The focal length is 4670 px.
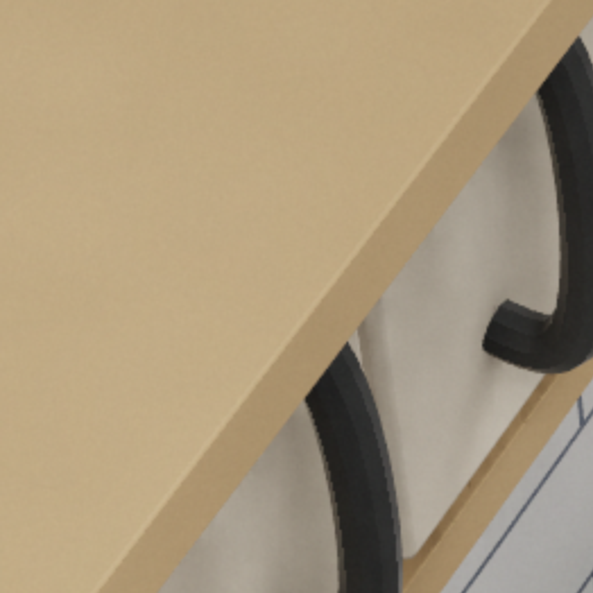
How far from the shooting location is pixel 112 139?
0.446 m

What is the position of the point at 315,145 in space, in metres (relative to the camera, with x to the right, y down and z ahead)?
(0.002, -0.014, 0.442)

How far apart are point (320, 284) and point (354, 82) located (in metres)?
0.027

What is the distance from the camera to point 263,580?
1.805 ft

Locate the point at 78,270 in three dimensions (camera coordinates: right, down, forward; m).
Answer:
(-0.020, -0.002, 0.434)

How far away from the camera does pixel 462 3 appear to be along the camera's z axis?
0.453 m

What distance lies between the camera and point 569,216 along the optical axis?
1.833 ft

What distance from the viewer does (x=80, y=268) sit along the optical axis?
1.424 ft

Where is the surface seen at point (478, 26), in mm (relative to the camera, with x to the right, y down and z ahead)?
(17, -26, 451)

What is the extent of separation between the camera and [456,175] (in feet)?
1.463

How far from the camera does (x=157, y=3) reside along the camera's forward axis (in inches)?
18.04

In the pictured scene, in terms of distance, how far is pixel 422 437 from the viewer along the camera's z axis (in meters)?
0.578

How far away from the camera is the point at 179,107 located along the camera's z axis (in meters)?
0.448

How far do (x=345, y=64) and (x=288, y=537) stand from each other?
0.115 metres
